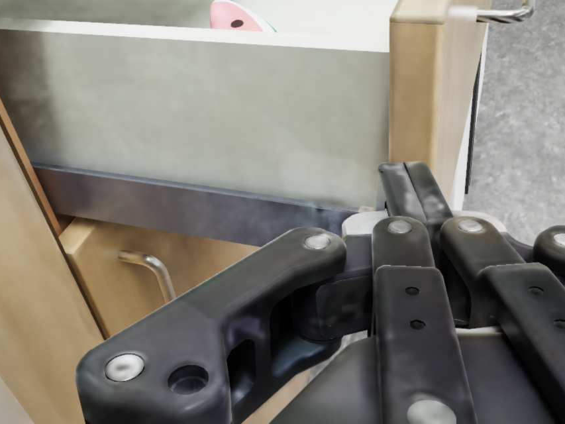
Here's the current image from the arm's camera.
distance from camera to the spot at pixel (277,353) (m): 0.126
distance from camera to the spot at pixel (505,110) (m): 1.674
distance from camera to the spot at pixel (483,236) (m): 0.122
distance from camera to the spot at pixel (258,293) (m): 0.107
